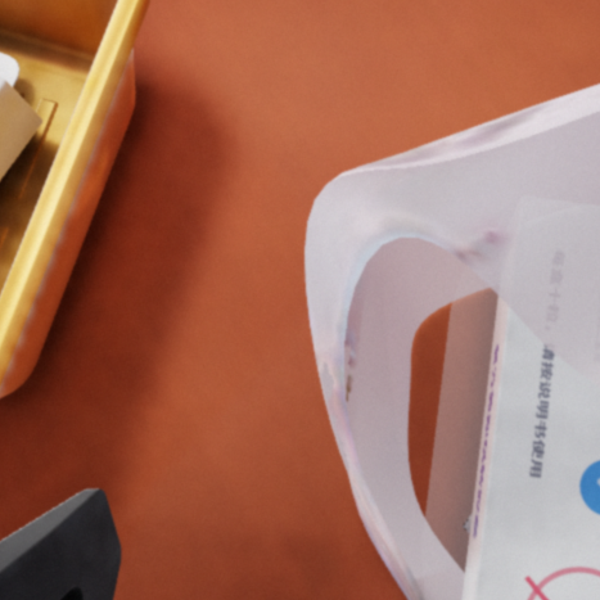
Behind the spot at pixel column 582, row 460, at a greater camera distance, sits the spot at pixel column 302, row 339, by 4.3 cm.
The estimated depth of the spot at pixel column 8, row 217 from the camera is 21.5 cm.
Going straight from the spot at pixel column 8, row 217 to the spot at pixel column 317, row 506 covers 11.5 cm.
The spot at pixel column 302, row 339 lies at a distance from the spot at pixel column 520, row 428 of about 6.5 cm.
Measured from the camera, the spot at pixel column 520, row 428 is 16.0 cm away.
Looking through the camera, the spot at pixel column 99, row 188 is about 20.8 cm away.
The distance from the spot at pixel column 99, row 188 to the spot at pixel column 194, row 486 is 8.4 cm.
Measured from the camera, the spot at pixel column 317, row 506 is 18.8 cm away.
